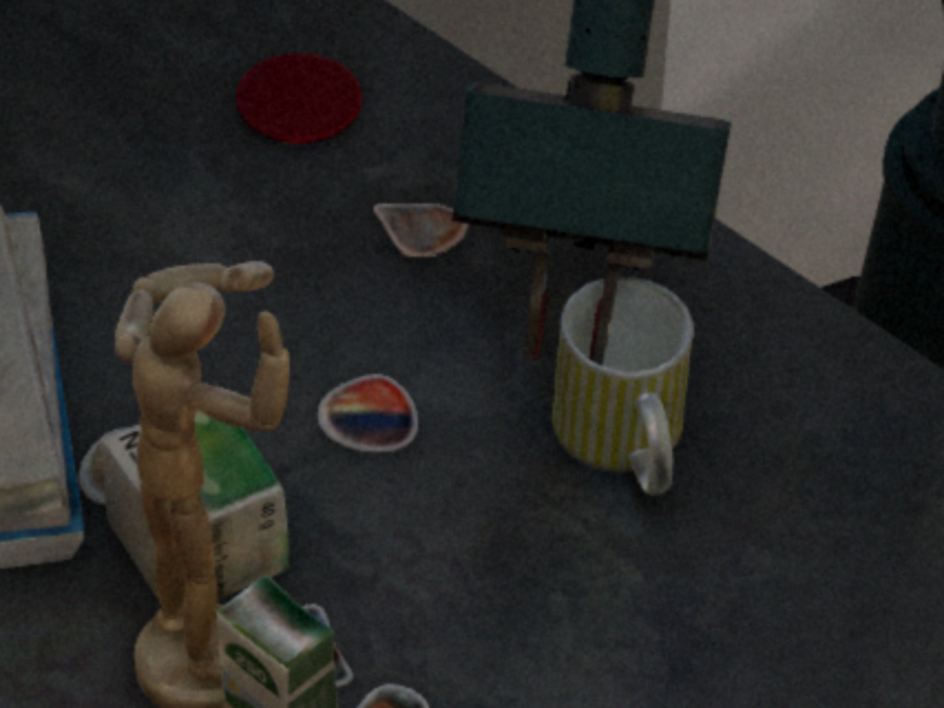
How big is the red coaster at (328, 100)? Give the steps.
Actual span ≈ 8.4 cm
Edge pixels: (236, 98), (362, 98)
Apparent span = 362 - 236 = 126 px
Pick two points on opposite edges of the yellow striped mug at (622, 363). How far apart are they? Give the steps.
Actual span ≈ 11.8 cm
Edge pixels: (610, 470), (633, 276)
Apparent span = sqrt((633 - 610)^2 + (470 - 276)^2) = 195 px
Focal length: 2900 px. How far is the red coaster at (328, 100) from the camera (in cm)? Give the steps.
Depth = focal length * actual span / apparent span = 2900 * 8.4 / 126 = 193.3 cm
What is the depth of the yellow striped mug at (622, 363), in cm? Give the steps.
Depth = focal length * actual span / apparent span = 2900 * 11.8 / 195 = 175.5 cm
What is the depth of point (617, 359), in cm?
179.5
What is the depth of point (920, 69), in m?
3.118
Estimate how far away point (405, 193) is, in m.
1.903
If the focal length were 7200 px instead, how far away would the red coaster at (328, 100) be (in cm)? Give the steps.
Depth = focal length * actual span / apparent span = 7200 * 8.4 / 126 = 480.0 cm
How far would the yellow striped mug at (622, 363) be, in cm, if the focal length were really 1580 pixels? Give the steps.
Depth = focal length * actual span / apparent span = 1580 * 11.8 / 195 = 95.6 cm
